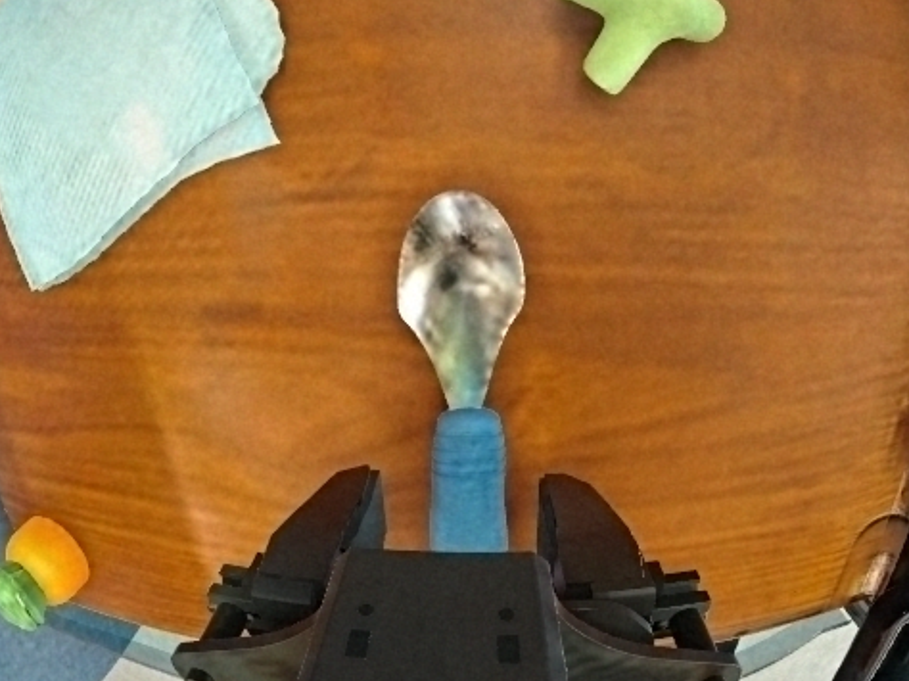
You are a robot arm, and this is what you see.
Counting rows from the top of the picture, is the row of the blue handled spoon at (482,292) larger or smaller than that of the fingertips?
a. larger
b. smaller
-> b
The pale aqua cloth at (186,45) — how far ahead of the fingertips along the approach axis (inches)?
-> 0.6 in.
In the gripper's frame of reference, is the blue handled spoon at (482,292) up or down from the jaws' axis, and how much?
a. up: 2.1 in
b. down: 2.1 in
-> a
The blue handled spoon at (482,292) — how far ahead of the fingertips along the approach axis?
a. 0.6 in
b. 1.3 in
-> a
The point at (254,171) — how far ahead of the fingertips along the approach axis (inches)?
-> 0.7 in.
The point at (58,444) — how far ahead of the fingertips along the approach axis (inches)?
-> 0.6 in.
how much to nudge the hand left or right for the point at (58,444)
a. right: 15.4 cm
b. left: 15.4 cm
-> b
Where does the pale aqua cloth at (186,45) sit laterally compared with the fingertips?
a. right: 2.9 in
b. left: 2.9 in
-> b
